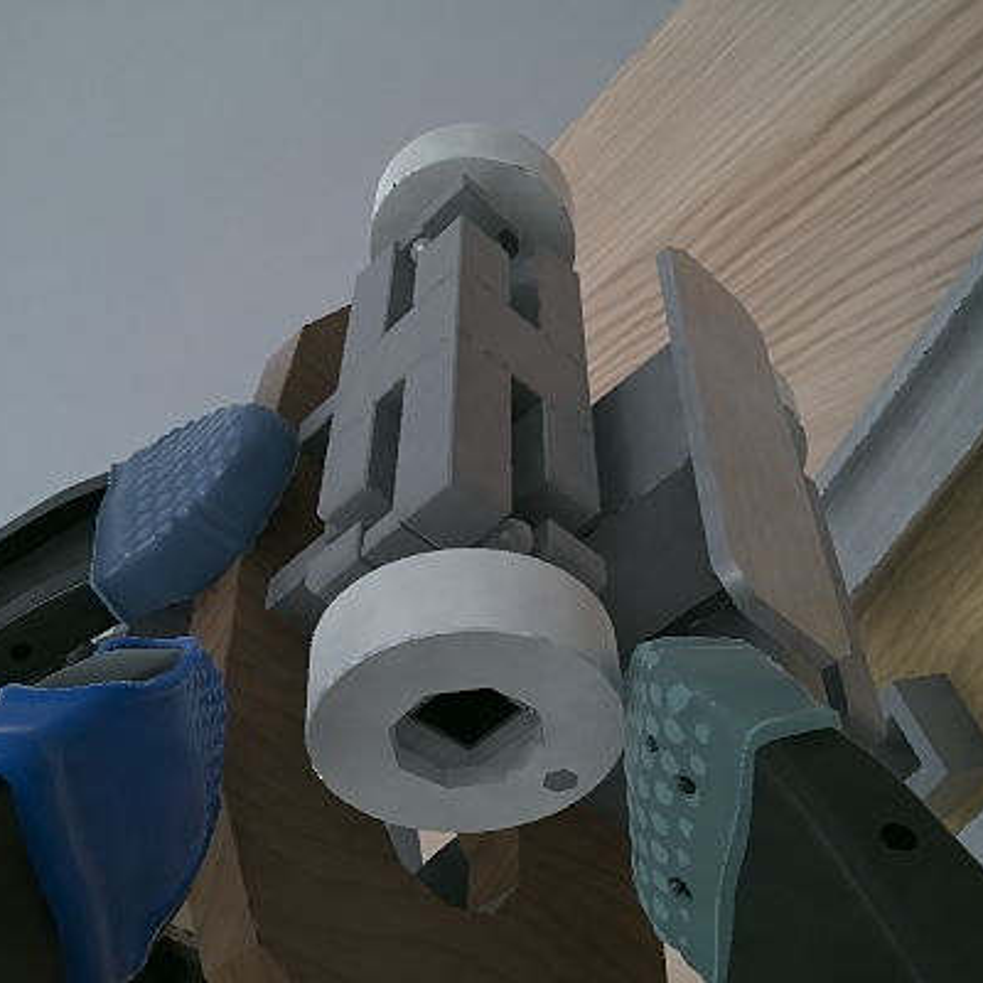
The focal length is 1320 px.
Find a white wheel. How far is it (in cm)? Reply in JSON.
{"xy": [426, 637], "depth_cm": 12.0}
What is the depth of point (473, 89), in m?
1.189
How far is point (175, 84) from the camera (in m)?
1.087
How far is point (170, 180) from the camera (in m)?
1.135
